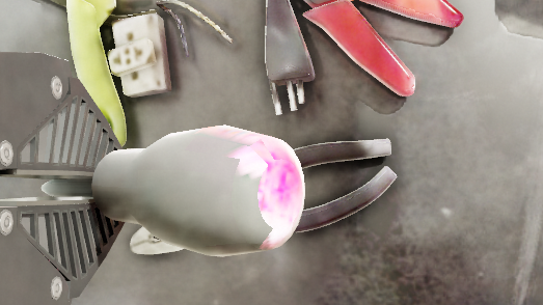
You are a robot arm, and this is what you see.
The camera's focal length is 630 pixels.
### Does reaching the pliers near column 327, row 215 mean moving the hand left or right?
Right, I think.

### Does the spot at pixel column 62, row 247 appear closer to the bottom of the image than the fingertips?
Yep.

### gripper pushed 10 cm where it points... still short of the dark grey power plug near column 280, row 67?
yep

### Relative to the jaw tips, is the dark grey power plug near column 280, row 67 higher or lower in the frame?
In the frame, the dark grey power plug near column 280, row 67 appears higher than the jaw tips.

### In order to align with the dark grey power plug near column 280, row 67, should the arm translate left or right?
Right.

